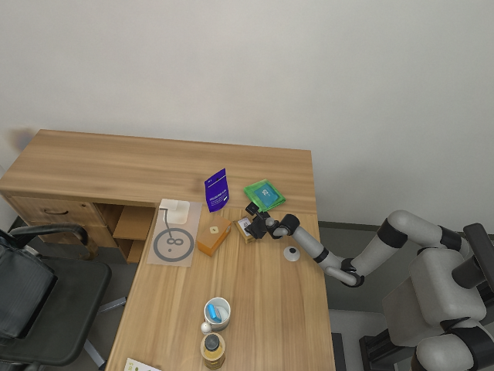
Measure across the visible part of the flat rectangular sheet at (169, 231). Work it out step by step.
Real span ≈ 18.8 cm
Edge pixels: (154, 229), (196, 237)
Span in the image = √((196 − 154)² + (237 − 229)²) = 43 px
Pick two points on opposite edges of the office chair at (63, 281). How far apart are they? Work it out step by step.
Real span ≈ 63.1 cm
Edge pixels: (63, 222), (63, 367)
Span in the image = 367 − 222 = 145 px
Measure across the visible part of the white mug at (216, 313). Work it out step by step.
Real span ≈ 11.7 cm
Edge pixels: (213, 331), (220, 297)
Span in the image = √((220 − 213)² + (331 − 297)²) = 35 px
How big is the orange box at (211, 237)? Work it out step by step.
Real span ≈ 16.7 cm
Edge pixels: (202, 251), (226, 219)
Span in the image = √((226 − 202)² + (251 − 219)²) = 40 px
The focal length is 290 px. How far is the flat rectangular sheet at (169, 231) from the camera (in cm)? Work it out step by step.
Distance from the camera = focal length × real span ÷ span in the image = 290 × 18.8 ÷ 43 = 126.8 cm
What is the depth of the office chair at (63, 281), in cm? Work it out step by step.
Distance from the camera = focal length × real span ÷ span in the image = 290 × 63.1 ÷ 145 = 126.2 cm
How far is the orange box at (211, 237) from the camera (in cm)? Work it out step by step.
Distance from the camera = focal length × real span ÷ span in the image = 290 × 16.7 ÷ 40 = 121.1 cm
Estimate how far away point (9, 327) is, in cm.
122.0
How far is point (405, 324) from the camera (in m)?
0.98
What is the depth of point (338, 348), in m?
1.57
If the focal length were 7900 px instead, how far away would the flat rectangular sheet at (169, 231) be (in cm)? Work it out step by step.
Distance from the camera = focal length × real span ÷ span in the image = 7900 × 18.8 ÷ 43 = 3454.0 cm
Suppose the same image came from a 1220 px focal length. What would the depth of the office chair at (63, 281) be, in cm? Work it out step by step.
Distance from the camera = focal length × real span ÷ span in the image = 1220 × 63.1 ÷ 145 = 530.9 cm
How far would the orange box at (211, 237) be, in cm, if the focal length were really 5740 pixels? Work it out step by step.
Distance from the camera = focal length × real span ÷ span in the image = 5740 × 16.7 ÷ 40 = 2396.4 cm
